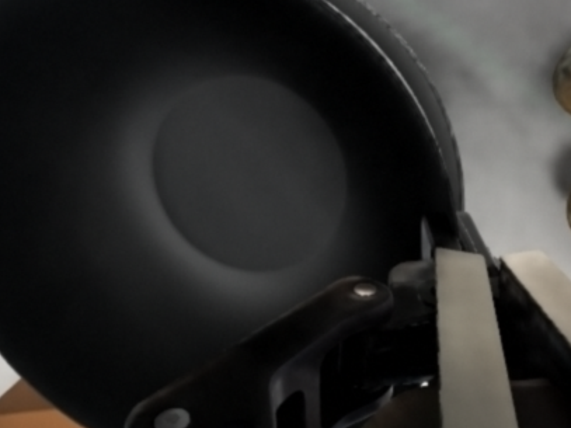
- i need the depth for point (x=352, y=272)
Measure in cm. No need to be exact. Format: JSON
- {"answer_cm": 23}
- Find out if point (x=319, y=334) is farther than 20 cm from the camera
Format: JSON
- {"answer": false}
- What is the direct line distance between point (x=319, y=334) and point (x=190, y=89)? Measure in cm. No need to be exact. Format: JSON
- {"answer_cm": 15}
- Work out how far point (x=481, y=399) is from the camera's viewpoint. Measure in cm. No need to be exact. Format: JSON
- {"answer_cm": 8}
